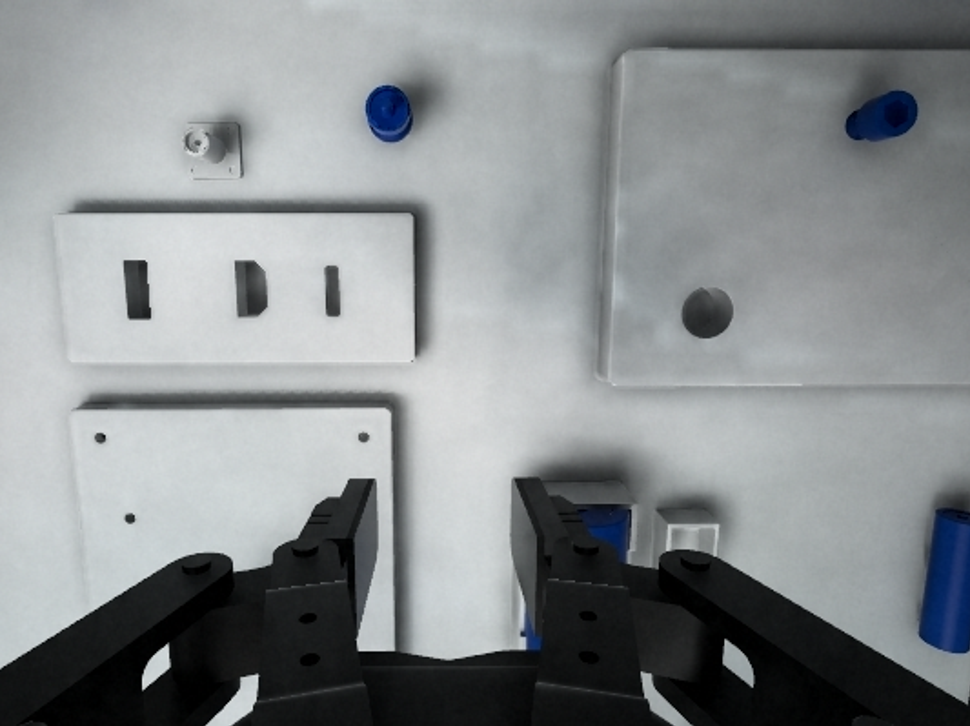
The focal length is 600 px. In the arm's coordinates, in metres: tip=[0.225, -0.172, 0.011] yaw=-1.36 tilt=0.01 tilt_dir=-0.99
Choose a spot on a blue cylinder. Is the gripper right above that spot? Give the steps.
Blue cylinder: pixel (939, 623)
Spot straight below the gripper: (440, 444)
Error right in the image: about 0.181 m
Error up in the image: about -0.066 m
Image right, in the arm's axes = (cos(yaw), sin(yaw)) = (cos(-1.36), sin(-1.36)) = (0.209, -0.978)
Image up, in the arm's axes = (-sin(yaw), cos(yaw)) = (0.978, 0.209)
Move = error right * image right + error up * image up = 0.181 * (0.209, -0.978) + (-0.066) * (0.978, 0.209) = (-0.027, -0.191) m
New position = tip + move = (0.225, -0.172) + (-0.027, -0.191) = (0.198, -0.363) m
Length of the move = sqrt((-0.027)^2 + (-0.191)^2) = 0.193 m
Lined up (within 0.02 m)? 0.193 >= 0.02, so no
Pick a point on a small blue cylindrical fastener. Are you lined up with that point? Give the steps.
Small blue cylindrical fastener: pixel (883, 122)
Spot straight below the gripper: (440, 444)
Error right in the image: about 0.128 m
Error up in the image: about 0.103 m
Image right, in the arm's axes = (cos(yaw), sin(yaw)) = (cos(-1.36), sin(-1.36)) = (0.209, -0.978)
Image up, in the arm's axes = (-sin(yaw), cos(yaw)) = (0.978, 0.209)
Move = error right * image right + error up * image up = 0.128 * (0.209, -0.978) + 0.103 * (0.978, 0.209) = (0.127, -0.104) m
New position = tip + move = (0.225, -0.172) + (0.127, -0.104) = (0.352, -0.276) m
Length of the move = sqrt(0.127^2 + (-0.104)^2) = 0.164 m
Lined up (within 0.02 m)? 0.164 >= 0.02, so no
